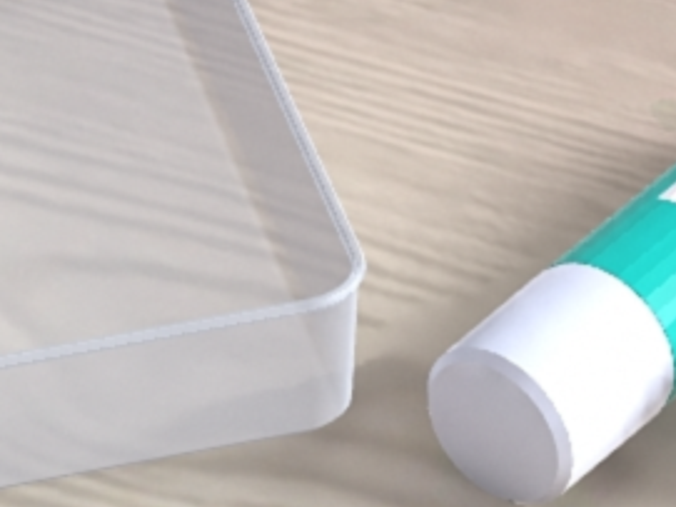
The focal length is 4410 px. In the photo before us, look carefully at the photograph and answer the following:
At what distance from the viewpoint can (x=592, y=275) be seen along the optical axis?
603 mm

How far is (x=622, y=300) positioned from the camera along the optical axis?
0.601 m

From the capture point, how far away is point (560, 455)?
0.591 meters

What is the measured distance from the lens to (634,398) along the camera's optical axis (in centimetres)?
59.9

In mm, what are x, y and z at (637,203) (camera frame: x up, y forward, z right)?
(7, 620, 42)

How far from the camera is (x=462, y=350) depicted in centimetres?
59.4

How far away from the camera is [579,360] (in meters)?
0.593

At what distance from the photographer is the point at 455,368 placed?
0.595 m

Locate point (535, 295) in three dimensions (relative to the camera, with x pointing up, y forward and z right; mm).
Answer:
(-6, 602, 27)

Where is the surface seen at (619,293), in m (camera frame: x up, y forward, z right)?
(-0.005, 0.602, 0.038)

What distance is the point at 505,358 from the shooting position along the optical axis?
0.590 m

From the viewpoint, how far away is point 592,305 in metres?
0.599
